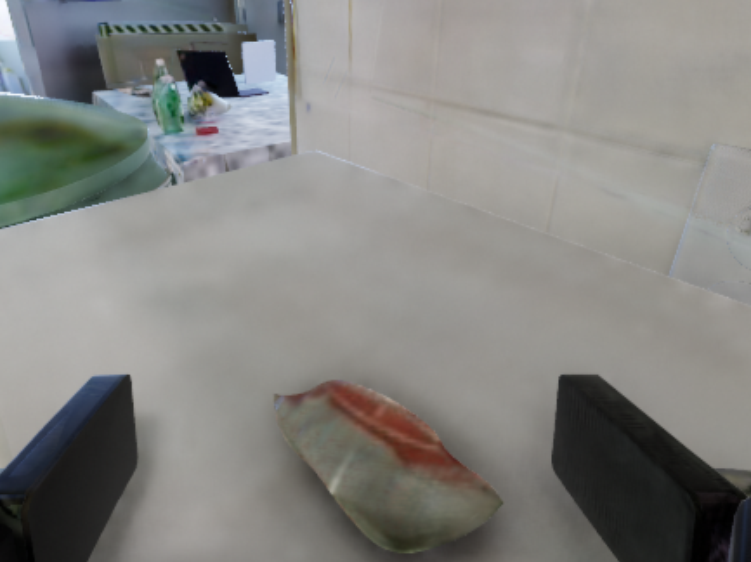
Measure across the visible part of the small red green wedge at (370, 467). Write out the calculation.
Physical size ≈ 2.6 cm
Edge pixels: (336, 501), (419, 419)
Size in the image = √((419 - 336)² + (501 - 419)²) = 117 px
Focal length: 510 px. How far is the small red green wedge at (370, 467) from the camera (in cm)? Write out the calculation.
Depth = focal length × physical size / size in the image = 510 × 2.6 / 117 = 11.3 cm
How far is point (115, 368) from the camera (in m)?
0.154
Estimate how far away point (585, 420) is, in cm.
9.1
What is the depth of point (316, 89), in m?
0.521
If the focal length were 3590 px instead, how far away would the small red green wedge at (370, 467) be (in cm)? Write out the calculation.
Depth = focal length × physical size / size in the image = 3590 × 2.6 / 117 = 79.8 cm
